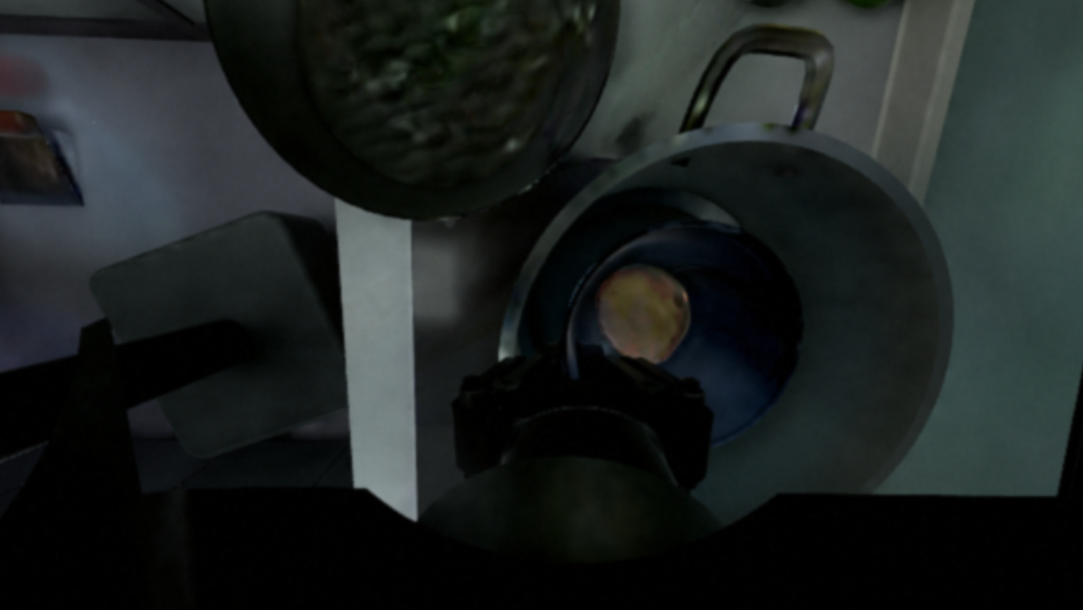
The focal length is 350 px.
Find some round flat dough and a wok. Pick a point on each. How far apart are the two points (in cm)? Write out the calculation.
Round flat dough: at (644, 314), depth ~ 29.8 cm
Wok: at (245, 11), depth ~ 28.7 cm
Difference across the image ~ 41.7 cm
Depth difference = 29.8 - 28.7 = 1.1 cm
Distance = sqrt(difference across the image**2 + depth difference**2) = sqrt(41.7**2 + 1.1**2) = 41.7 cm
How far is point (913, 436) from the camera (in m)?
0.20
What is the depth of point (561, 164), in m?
0.37
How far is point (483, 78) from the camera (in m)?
0.32
